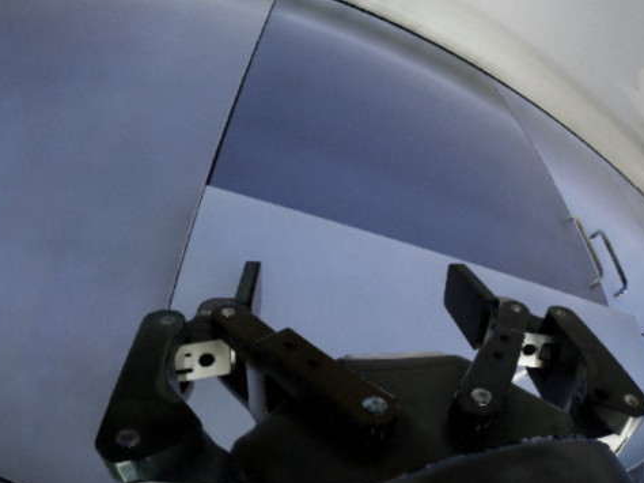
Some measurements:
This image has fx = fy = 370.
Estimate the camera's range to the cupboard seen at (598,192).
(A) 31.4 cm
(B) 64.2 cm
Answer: B
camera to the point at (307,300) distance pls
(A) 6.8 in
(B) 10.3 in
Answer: A
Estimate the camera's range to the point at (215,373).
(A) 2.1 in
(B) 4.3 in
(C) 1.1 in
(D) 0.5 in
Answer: B
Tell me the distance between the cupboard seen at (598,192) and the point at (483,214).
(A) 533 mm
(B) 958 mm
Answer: A
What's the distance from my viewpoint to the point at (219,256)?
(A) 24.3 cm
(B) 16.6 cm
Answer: B
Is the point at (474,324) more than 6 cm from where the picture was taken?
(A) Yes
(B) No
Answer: A
